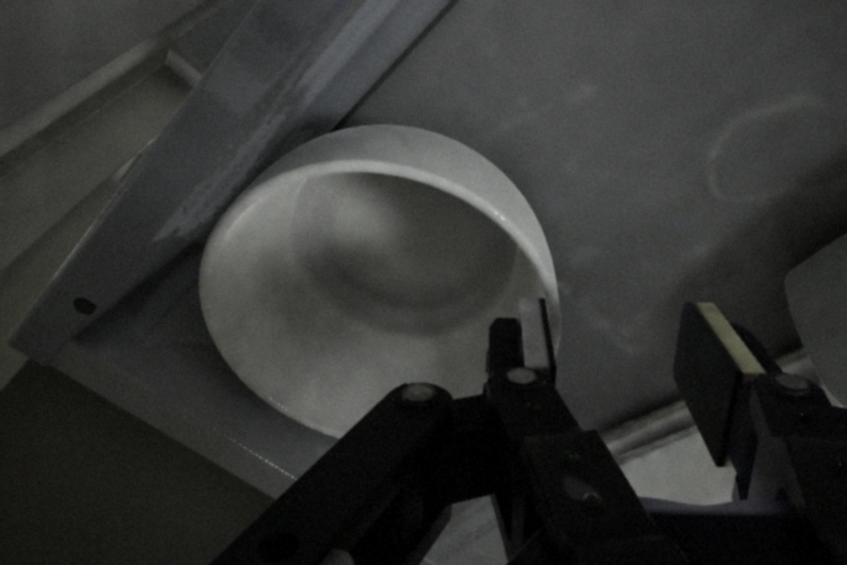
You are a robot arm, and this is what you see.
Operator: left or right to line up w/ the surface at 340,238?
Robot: Left.
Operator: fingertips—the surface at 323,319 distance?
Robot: 4.1 inches.
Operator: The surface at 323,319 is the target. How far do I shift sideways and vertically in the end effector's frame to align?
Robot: Left: 3.4 inches and down: 0.9 inches.
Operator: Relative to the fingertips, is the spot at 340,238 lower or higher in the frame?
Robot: Higher.
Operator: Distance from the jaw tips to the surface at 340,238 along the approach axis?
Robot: 2.5 inches.
